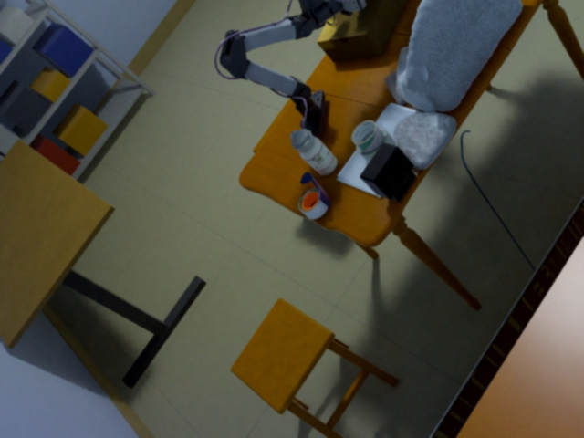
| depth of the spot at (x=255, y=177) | 2.5m. |
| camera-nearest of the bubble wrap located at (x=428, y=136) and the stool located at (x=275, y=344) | The bubble wrap. |
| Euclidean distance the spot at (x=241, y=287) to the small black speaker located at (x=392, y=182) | 1.6m. |
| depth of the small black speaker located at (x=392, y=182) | 2.0m. |
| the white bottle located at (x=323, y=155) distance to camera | 2.2m. |
